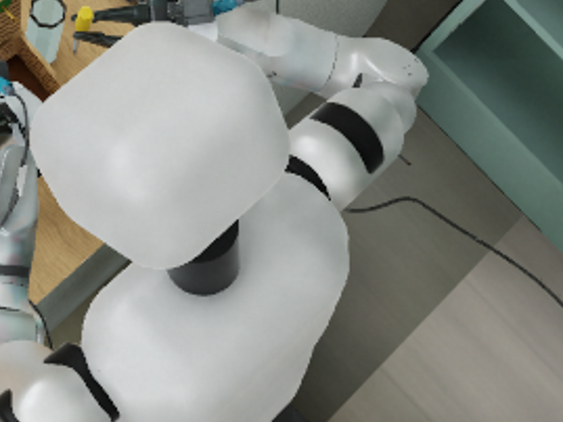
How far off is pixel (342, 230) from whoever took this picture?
118.0 centimeters
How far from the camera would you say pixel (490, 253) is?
209.3 centimeters
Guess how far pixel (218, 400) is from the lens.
110.7 centimeters
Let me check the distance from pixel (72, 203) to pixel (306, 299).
24.8 centimeters
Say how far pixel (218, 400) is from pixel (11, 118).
43.9 centimeters
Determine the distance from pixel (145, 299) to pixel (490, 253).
107.9 centimeters
